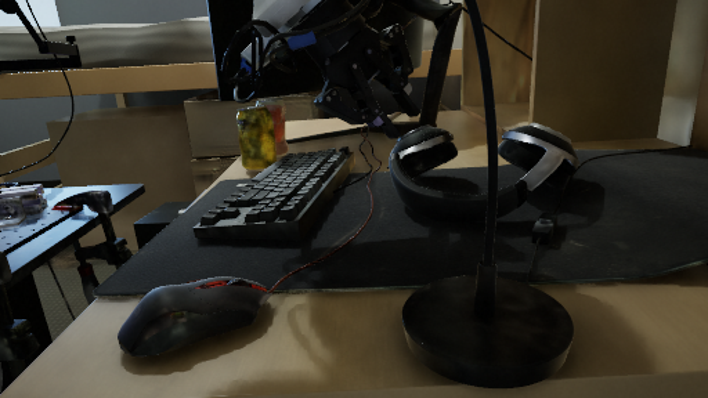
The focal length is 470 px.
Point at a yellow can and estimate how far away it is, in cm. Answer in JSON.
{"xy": [262, 151], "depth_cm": 86.2}
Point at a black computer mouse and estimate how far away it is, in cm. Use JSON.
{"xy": [231, 311], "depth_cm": 37.1}
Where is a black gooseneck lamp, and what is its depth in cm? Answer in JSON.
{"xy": [517, 342], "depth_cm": 31.3}
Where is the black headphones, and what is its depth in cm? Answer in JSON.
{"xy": [418, 155], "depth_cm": 67.1}
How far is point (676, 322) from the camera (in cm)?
35.6
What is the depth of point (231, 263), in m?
0.50
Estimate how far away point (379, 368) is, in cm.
32.8
